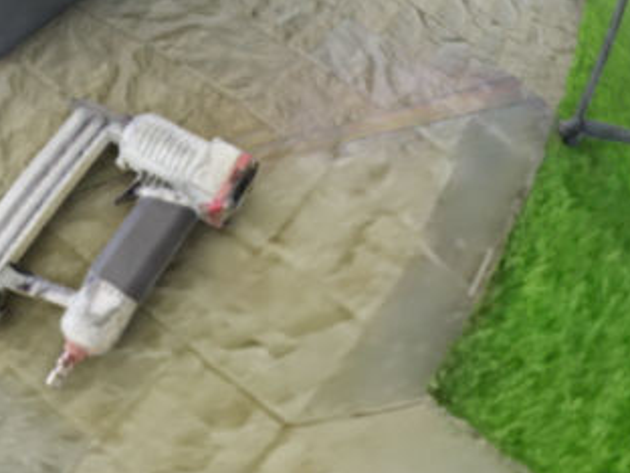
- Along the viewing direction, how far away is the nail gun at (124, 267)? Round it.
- About 30 cm
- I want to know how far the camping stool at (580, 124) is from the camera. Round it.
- About 52 cm
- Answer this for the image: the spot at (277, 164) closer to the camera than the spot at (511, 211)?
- Yep
